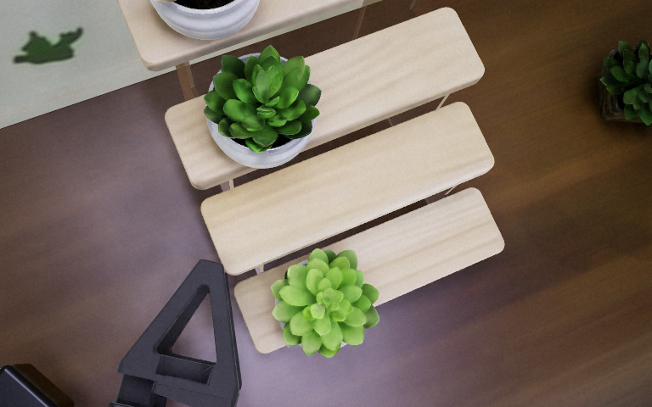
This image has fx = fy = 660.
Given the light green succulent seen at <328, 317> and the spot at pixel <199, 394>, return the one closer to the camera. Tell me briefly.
Should be the spot at pixel <199, 394>.

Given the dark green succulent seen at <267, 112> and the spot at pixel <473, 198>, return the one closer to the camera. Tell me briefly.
Should be the dark green succulent seen at <267, 112>.

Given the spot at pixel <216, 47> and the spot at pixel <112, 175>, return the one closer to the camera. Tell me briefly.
Should be the spot at pixel <216, 47>.

